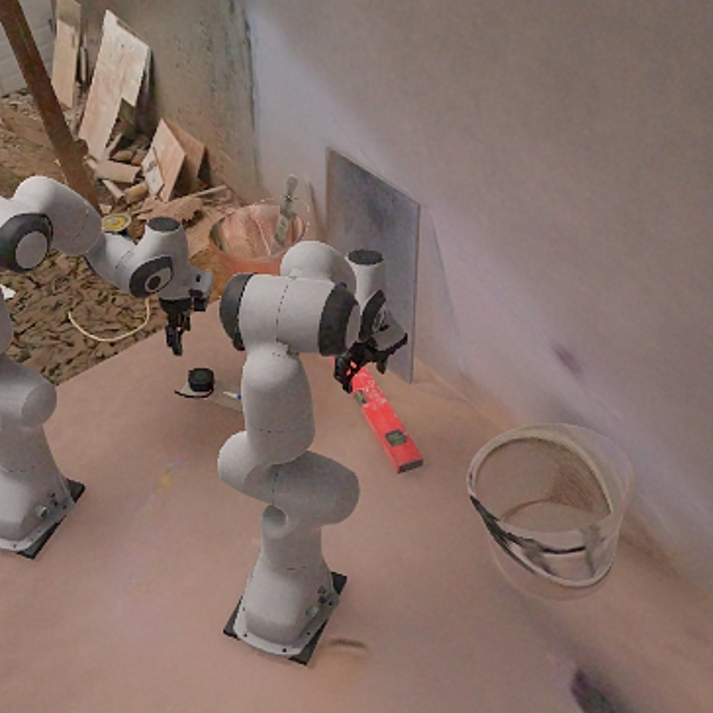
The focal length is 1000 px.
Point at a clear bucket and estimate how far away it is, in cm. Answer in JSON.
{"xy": [563, 476], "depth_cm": 200.4}
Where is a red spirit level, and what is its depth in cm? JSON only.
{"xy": [371, 406], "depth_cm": 226.0}
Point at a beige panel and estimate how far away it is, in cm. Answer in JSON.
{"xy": [104, 104], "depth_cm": 305.3}
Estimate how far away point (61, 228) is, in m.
1.797
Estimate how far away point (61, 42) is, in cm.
330.8
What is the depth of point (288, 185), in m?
2.425
